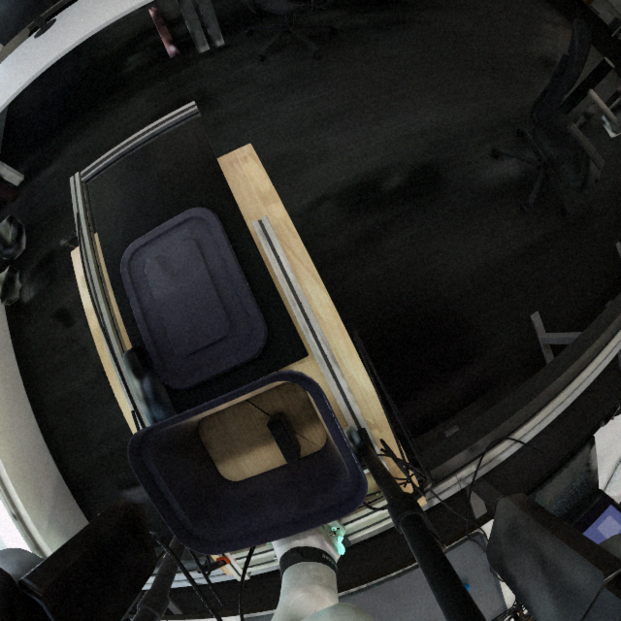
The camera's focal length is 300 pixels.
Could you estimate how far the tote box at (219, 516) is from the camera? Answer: 51.7 cm
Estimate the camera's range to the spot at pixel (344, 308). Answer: 141.0 cm
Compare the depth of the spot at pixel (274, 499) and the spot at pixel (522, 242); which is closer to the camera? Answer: the spot at pixel (274, 499)
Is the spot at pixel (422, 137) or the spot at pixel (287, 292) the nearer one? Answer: the spot at pixel (287, 292)
